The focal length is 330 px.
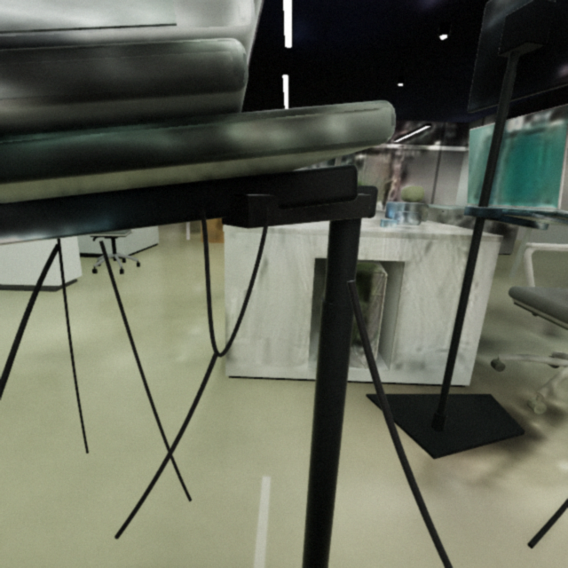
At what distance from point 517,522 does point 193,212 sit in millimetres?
1277

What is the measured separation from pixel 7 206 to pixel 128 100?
15.8cm

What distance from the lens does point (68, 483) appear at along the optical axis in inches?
39.75

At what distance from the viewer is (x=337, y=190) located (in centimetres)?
19.5

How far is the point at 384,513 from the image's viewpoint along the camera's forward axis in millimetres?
954

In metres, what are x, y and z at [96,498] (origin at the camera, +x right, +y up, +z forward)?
(-0.554, -0.632, 0.965)

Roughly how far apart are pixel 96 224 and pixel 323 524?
0.381 m

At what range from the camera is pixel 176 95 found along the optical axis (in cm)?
6.3

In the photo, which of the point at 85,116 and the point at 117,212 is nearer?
the point at 85,116

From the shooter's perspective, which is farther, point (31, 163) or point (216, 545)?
point (216, 545)

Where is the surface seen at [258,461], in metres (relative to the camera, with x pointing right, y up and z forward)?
(-0.087, -0.607, 1.121)

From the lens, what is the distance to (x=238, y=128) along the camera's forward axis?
0.077 meters

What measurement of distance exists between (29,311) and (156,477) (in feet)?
0.414

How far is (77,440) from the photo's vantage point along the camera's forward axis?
3.865 ft

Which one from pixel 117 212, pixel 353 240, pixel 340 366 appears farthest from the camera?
pixel 340 366

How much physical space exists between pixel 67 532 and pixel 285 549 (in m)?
0.578

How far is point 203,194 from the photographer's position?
184 mm

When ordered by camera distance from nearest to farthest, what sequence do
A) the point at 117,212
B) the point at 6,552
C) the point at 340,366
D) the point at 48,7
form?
the point at 48,7 → the point at 117,212 → the point at 340,366 → the point at 6,552

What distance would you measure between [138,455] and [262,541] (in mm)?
522

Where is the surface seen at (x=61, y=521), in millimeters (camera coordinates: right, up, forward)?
(-608, -650, 895)

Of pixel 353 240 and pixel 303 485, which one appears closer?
pixel 353 240

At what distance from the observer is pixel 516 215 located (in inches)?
38.13

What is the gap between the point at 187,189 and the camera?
0.597ft
